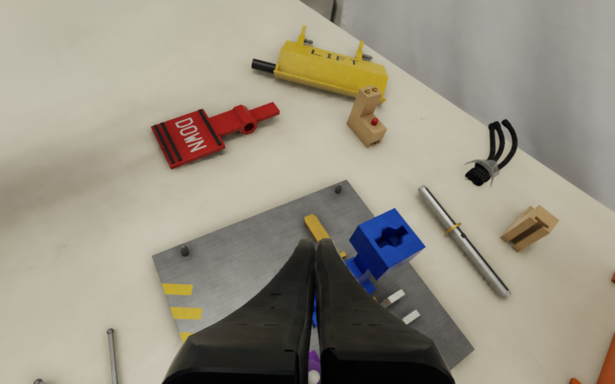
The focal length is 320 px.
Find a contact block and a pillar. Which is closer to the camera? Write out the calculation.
Contact block: at (537, 218), depth: about 34.3 cm
Pillar: at (376, 246), depth: about 22.1 cm
Depths: 22.1 < 34.3
Closer: pillar
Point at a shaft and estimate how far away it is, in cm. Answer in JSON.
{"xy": [438, 209], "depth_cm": 36.7}
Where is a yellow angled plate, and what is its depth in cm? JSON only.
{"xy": [317, 62], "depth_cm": 47.8}
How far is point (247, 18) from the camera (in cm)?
56.1
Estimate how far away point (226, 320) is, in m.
0.069
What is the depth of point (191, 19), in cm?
52.7
